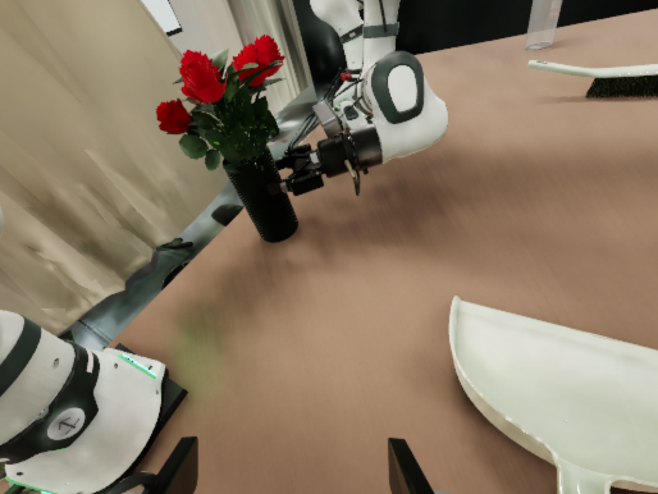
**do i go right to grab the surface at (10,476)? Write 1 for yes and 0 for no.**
0

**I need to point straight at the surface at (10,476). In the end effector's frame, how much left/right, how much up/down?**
31.0 cm left, 14.9 cm down

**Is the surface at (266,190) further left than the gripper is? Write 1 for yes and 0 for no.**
1

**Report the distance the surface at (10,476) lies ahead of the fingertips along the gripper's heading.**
Approx. 17.5 cm

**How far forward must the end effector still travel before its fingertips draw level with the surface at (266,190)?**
Approx. 39.2 cm

